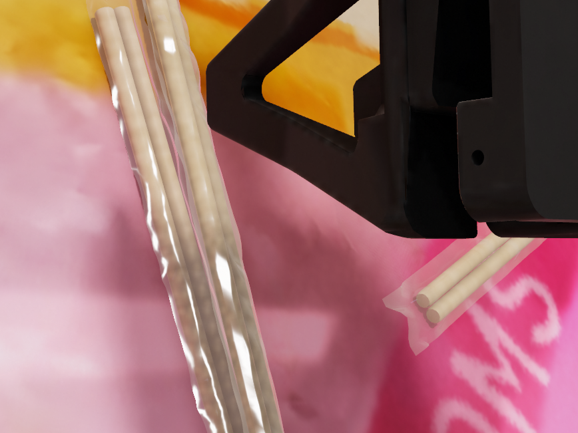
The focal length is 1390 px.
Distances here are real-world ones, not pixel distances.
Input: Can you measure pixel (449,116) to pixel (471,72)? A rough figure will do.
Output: 1 cm
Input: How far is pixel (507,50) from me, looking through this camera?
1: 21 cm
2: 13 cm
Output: 1
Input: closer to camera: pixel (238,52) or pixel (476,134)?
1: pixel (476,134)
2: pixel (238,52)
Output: 1
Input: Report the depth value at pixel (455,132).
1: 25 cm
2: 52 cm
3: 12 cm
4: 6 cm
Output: 1
